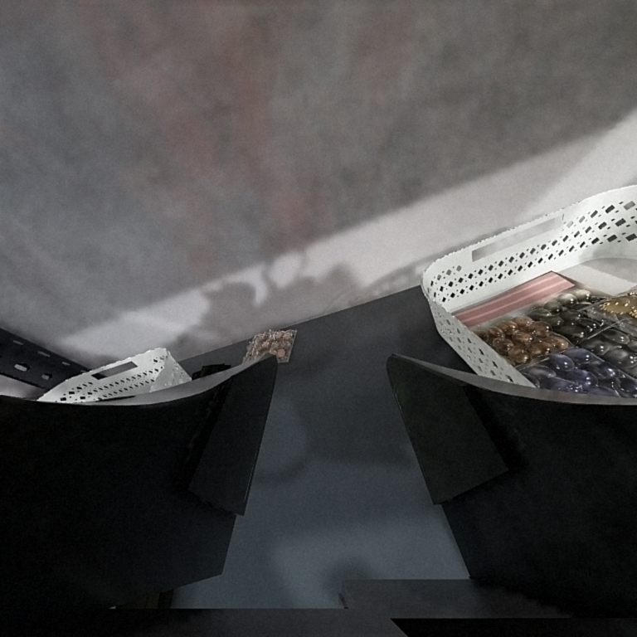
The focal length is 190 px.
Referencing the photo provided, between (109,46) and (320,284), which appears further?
(320,284)

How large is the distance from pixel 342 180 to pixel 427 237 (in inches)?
5.39

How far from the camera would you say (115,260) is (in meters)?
0.240

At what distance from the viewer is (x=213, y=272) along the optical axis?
26.3 cm

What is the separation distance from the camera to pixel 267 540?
0.498ft

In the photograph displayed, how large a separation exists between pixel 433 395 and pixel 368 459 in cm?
13.5

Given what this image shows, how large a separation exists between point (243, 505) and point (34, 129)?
0.329 m

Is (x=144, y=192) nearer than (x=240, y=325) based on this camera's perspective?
Yes

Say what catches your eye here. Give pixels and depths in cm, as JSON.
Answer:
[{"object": "white basket", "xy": [619, 264], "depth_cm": 20.9}]

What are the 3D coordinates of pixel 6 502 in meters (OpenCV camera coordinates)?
(-0.031, 0.018, 0.019)

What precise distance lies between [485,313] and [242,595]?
1.080 feet

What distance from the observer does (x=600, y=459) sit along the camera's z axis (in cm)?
3.0

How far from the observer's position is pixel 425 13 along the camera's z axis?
0.464 ft

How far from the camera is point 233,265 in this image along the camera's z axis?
258 mm

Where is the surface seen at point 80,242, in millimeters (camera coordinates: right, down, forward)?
(-281, -89, 224)

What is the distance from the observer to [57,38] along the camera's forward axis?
0.444 feet

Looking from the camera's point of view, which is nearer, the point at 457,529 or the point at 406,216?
the point at 457,529

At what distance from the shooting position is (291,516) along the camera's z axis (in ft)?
0.515
